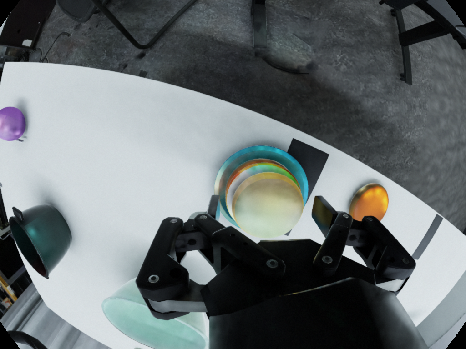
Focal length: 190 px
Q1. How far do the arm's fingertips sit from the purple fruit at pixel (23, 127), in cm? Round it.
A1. Approx. 40 cm

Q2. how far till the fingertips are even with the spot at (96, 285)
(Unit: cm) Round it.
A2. Approx. 3 cm

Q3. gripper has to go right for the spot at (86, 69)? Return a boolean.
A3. False

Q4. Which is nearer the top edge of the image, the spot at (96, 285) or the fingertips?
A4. The fingertips

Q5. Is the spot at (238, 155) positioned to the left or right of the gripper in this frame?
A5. Left

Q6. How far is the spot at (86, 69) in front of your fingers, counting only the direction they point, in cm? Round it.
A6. Approx. 3 cm

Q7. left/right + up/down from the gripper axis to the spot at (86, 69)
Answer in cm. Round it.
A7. Left 22 cm, up 15 cm

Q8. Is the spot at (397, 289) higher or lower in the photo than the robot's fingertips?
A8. Lower

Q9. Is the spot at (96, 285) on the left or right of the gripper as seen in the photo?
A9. Left

